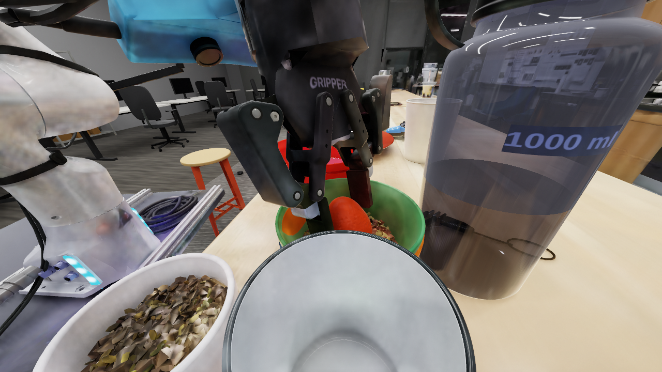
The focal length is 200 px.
Which is at less depth: the point at (155,29) or the point at (218,55)?
The point at (155,29)
how far away is the point at (168,60) from the camera in this shot
Roughly 14.5 cm
Tell me the distance from the camera to the point at (227,5).
Roughly 12.9 cm
Work out whether the point at (340,272) or the point at (183,275) is the more distant one.
The point at (183,275)
